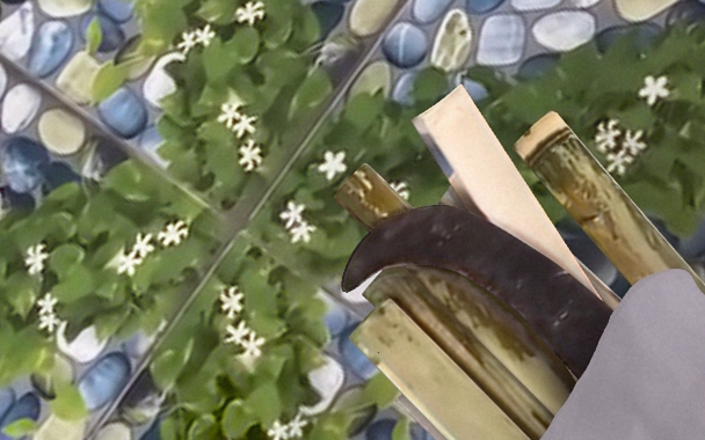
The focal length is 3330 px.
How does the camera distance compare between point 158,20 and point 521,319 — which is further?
point 158,20

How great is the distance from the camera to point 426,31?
2.488 meters

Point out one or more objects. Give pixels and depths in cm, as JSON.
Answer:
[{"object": "mottled bamboo strip", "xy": [544, 144], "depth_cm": 210.0}, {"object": "wide olive bamboo strip", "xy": [462, 400], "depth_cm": 204.7}, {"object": "flat grey sheet", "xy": [647, 351], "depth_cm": 191.3}, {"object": "machete", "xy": [433, 236], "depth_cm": 208.7}]

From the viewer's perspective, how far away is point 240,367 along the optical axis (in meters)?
2.455

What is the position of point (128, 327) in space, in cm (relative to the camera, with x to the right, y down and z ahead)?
(-16.9, 8.1, 251.1)

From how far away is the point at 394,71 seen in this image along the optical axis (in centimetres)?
248.7

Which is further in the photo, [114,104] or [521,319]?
[114,104]

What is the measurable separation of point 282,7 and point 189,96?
99mm

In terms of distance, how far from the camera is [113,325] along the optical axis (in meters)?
2.517

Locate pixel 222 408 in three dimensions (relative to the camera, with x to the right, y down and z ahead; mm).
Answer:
(-96, 138, 2450)

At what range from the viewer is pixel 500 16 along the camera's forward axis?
2.464m

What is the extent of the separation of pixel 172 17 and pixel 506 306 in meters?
0.619

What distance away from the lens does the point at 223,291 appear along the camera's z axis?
248.5 centimetres

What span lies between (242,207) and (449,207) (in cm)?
43.7

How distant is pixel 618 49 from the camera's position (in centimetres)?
241.1

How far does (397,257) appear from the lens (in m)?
2.093

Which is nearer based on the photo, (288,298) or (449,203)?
(449,203)

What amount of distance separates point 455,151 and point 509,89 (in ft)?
1.103
